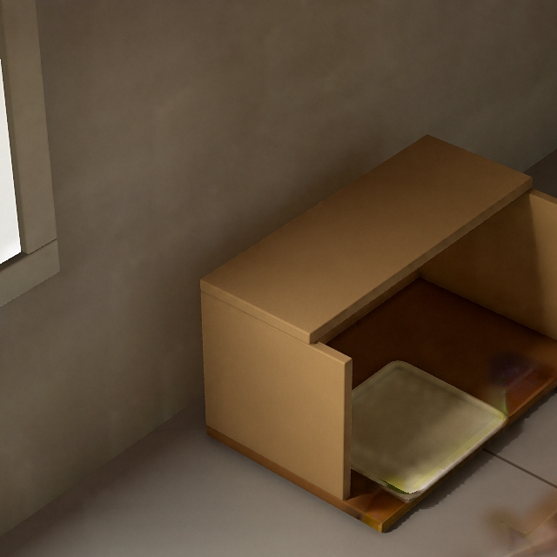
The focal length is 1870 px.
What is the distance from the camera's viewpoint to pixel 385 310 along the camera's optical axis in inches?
67.26

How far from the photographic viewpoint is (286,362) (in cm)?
146.2

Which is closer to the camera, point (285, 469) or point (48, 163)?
point (48, 163)

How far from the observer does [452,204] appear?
5.172 ft

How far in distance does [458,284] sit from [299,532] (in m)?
0.34

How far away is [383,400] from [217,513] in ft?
0.62

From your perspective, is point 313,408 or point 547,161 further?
point 547,161

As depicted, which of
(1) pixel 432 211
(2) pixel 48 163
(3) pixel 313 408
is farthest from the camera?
(1) pixel 432 211

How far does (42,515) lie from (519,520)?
0.38 meters

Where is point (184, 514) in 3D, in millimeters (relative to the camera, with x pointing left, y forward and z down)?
(75, 1500, 190)

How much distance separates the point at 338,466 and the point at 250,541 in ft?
0.30

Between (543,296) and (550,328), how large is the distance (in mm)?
32

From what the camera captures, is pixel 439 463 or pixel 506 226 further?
pixel 506 226

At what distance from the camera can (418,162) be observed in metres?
1.63

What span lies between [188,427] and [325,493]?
0.495ft

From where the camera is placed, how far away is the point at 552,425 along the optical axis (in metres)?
1.59

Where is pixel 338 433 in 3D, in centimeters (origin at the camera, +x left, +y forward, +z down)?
(-4.7, 145.8, 12.1)

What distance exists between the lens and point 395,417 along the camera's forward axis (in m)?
1.58

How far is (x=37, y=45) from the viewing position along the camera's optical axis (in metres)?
1.29

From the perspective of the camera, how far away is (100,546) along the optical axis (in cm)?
147.0

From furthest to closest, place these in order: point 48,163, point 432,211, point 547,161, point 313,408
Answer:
point 547,161, point 432,211, point 313,408, point 48,163

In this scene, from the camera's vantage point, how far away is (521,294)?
1671 mm

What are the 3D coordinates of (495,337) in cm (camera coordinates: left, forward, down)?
(-19.5, 167.3, 5.3)
